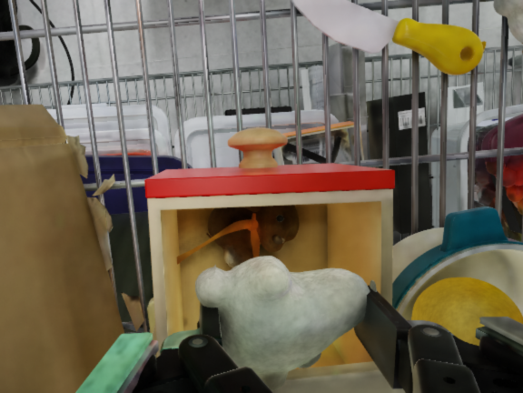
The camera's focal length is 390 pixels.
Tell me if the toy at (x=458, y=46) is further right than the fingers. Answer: Yes
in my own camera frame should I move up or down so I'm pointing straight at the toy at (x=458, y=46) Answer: up
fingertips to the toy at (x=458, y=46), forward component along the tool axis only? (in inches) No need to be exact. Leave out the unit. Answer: 4
